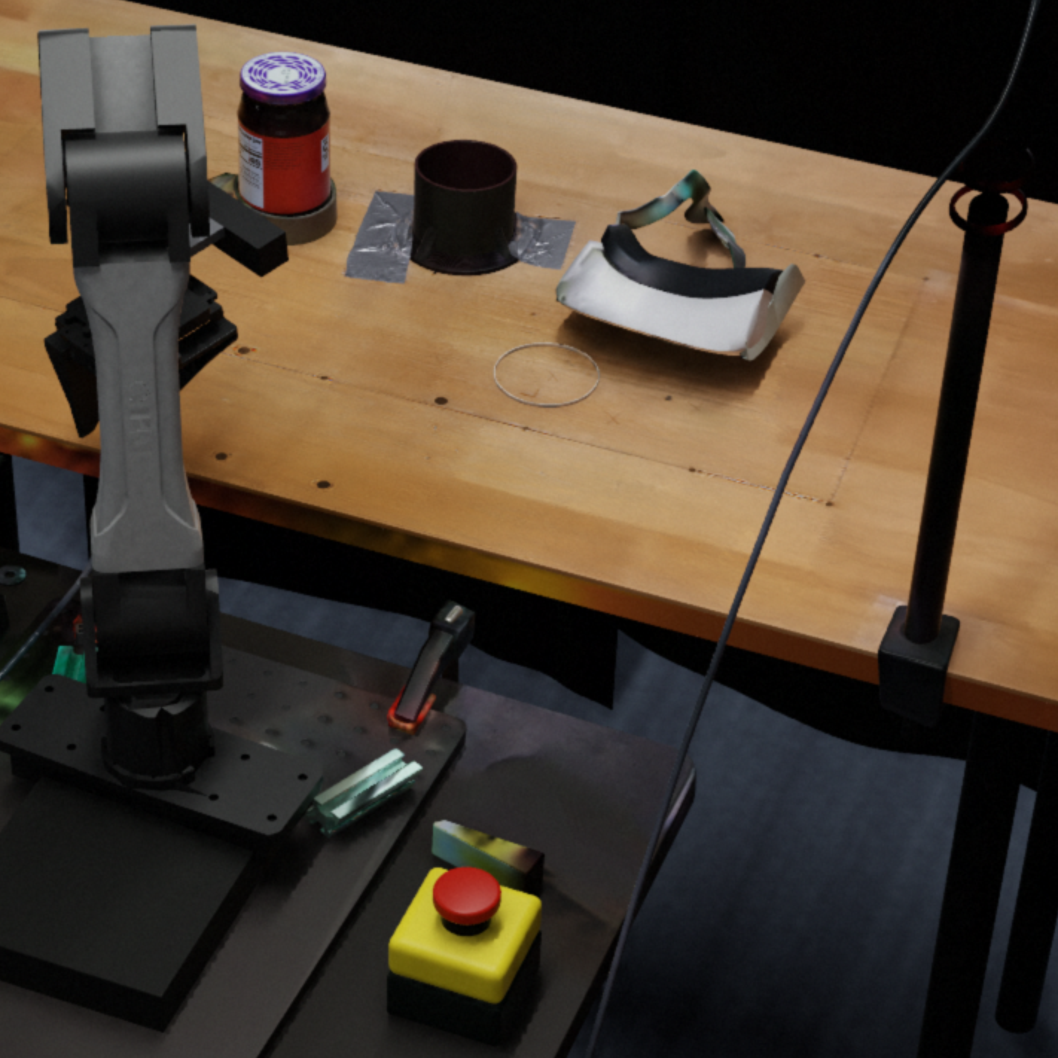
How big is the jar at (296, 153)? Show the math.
Real span ≈ 7.1 cm
Edge pixels: (238, 155), (330, 153)
Span in the image = √((330 − 238)² + (155 − 153)²) = 92 px
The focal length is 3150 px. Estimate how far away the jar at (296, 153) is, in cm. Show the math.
Distance from the camera = focal length × real span ÷ span in the image = 3150 × 7.1 ÷ 92 = 243.1 cm
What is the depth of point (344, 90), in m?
2.657
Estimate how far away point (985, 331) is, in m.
1.945
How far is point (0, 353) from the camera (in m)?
2.349
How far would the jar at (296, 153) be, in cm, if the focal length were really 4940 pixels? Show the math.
Distance from the camera = focal length × real span ÷ span in the image = 4940 × 7.1 ÷ 92 = 381.2 cm
